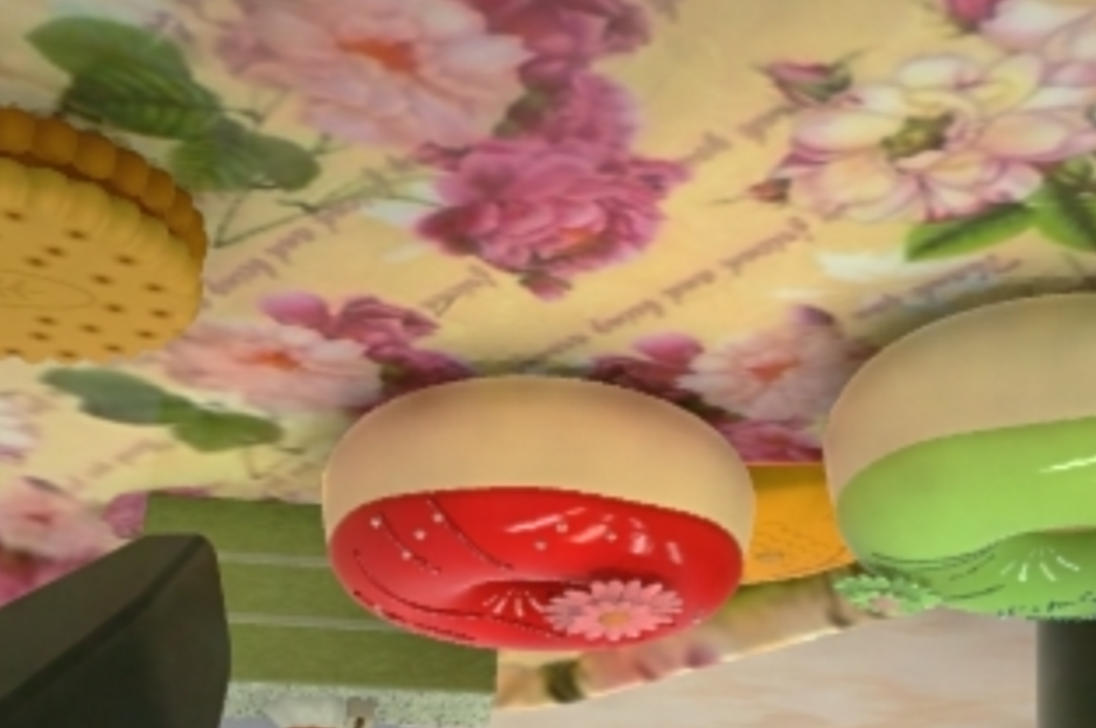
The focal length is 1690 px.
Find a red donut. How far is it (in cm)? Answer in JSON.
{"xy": [540, 474], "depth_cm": 24.2}
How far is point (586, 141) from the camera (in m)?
0.195
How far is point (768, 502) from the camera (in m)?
0.287
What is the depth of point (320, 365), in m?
0.253
